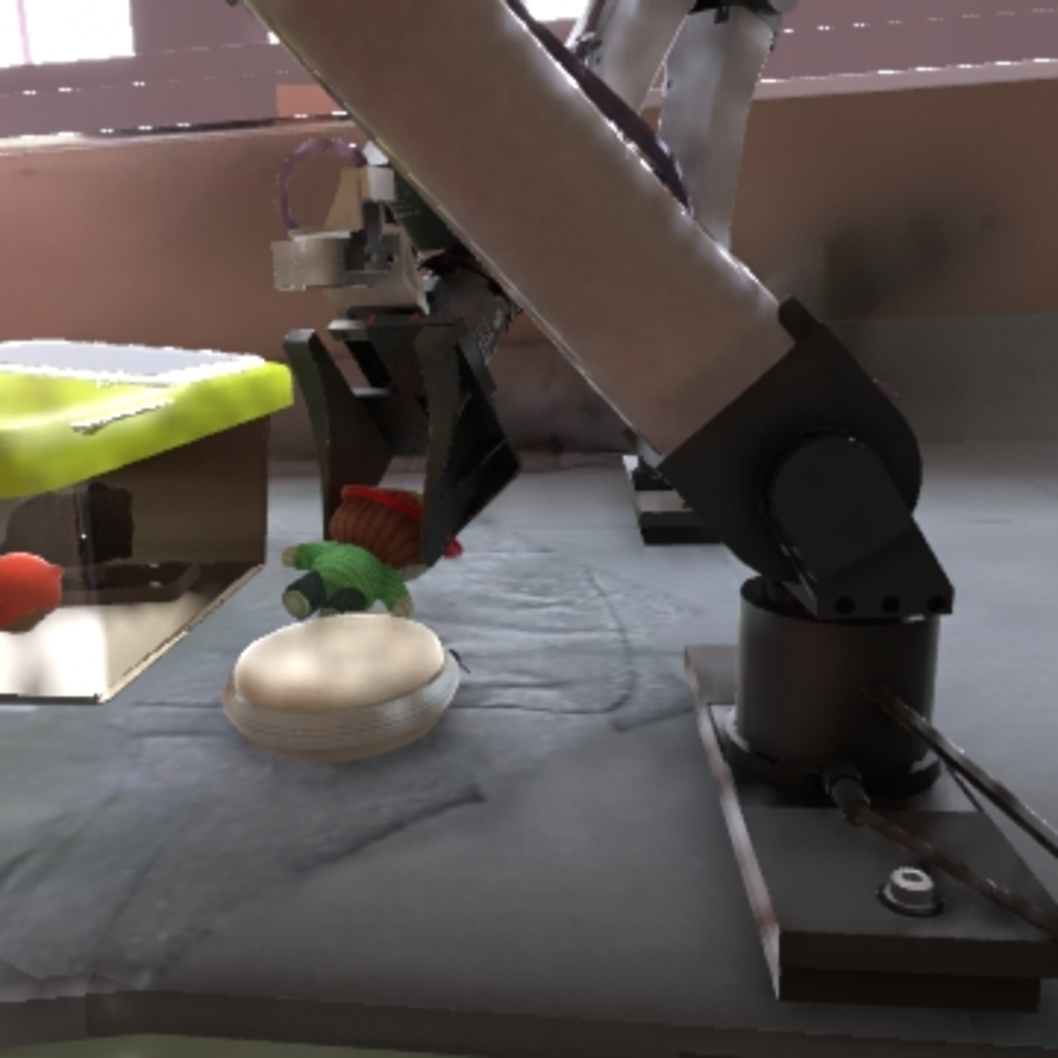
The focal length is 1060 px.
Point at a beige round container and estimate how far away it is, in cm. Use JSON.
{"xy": [348, 697], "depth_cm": 42.2}
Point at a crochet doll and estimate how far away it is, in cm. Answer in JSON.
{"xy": [377, 565], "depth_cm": 55.4}
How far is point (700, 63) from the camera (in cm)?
73.6
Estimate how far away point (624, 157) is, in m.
0.301
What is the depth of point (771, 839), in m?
0.316
